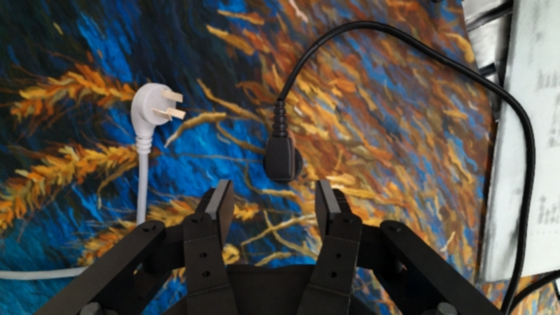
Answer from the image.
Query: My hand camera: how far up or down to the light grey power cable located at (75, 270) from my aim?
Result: 121 millimetres down
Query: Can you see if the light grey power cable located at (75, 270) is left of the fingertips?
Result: Yes
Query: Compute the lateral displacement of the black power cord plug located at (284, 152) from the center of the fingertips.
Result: 7 millimetres right
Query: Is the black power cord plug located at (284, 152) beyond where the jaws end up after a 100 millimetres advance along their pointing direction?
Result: No
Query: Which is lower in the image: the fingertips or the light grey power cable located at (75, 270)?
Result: The light grey power cable located at (75, 270)
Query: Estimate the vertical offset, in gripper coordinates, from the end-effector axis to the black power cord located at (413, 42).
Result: 84 millimetres up
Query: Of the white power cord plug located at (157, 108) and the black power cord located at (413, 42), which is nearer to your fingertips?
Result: The white power cord plug
